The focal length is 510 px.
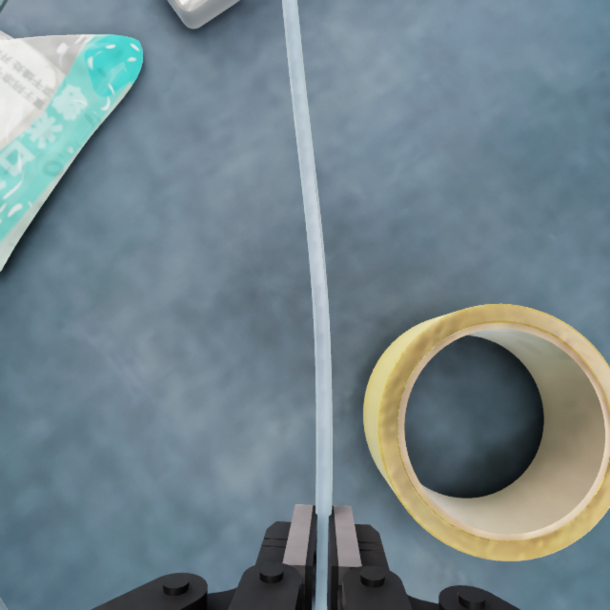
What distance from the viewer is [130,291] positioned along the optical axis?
0.26 metres

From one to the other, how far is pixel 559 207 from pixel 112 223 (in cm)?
23.6

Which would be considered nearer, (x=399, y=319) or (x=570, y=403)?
(x=570, y=403)

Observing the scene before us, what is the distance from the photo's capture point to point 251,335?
0.26 meters

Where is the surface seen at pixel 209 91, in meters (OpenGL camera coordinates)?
(-0.052, 0.116, -0.274)

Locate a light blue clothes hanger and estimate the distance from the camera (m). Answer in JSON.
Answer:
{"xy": [318, 328], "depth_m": 0.139}

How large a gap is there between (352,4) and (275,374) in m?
0.21

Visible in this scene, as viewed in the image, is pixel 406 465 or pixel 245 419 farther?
pixel 245 419

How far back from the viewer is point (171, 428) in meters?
0.26

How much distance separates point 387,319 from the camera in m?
0.26

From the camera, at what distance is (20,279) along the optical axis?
0.26 meters

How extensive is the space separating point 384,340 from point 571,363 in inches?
3.38

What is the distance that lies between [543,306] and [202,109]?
20.9 cm

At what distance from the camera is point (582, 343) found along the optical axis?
0.21 meters

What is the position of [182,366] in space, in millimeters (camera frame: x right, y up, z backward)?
(-63, -31, -258)

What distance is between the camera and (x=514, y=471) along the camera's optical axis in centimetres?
25.4

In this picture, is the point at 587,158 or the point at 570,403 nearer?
the point at 570,403

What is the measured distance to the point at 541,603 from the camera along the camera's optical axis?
0.25 m

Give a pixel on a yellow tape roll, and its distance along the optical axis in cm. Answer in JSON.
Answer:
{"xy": [498, 519], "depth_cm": 21.7}
